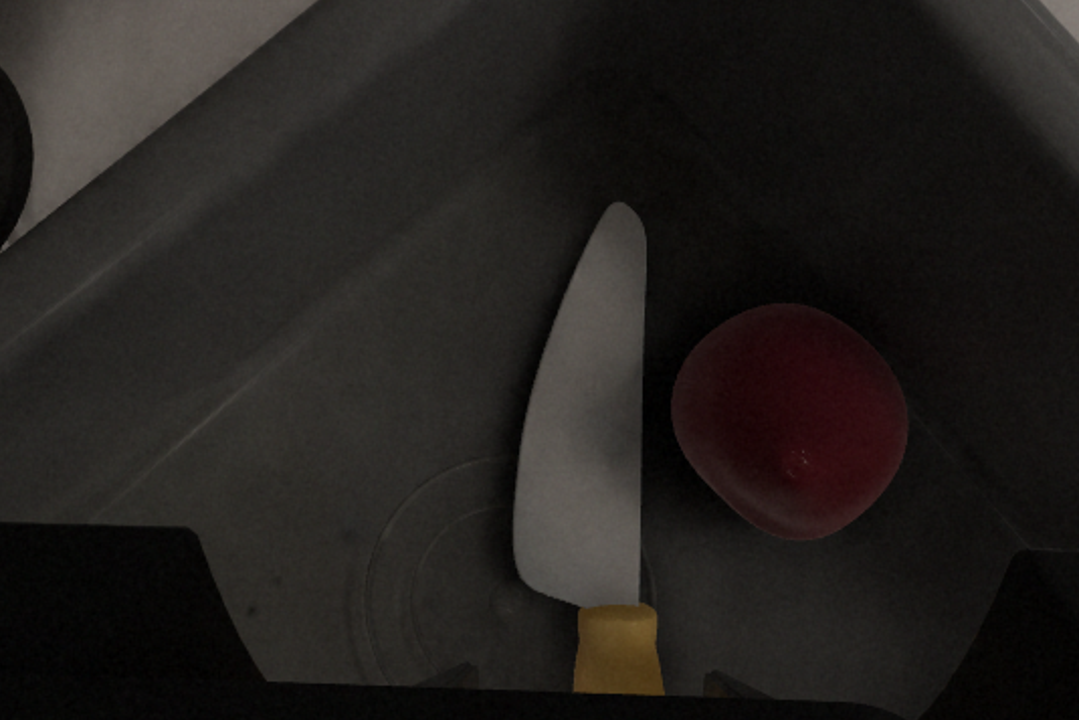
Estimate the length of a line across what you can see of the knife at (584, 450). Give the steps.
Real span ≈ 2.4 cm
Endpoints: (519, 453), (642, 448)
Span in pixels = √((642 − 519)² + (453 − 448)²) = 123 px
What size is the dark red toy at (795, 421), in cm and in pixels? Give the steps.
Real span ≈ 4.0 cm
Endpoints: (708, 333), (874, 500)
Span in pixels = √((874 − 708)² + (500 − 333)²) = 235 px
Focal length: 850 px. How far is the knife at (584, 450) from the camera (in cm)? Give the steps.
Depth = focal length × real span / span in pixels = 850 × 2.4 / 123 = 16.6 cm
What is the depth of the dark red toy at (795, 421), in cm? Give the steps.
Depth = focal length × real span / span in pixels = 850 × 4.0 / 235 = 14.5 cm
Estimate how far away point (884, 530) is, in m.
0.165
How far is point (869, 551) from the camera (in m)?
0.165
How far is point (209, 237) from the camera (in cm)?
11.4
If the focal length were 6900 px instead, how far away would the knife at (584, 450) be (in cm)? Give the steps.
Depth = focal length × real span / span in pixels = 6900 × 2.4 / 123 = 134.6 cm
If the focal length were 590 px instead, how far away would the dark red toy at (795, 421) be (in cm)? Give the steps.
Depth = focal length × real span / span in pixels = 590 × 4.0 / 235 = 10.0 cm
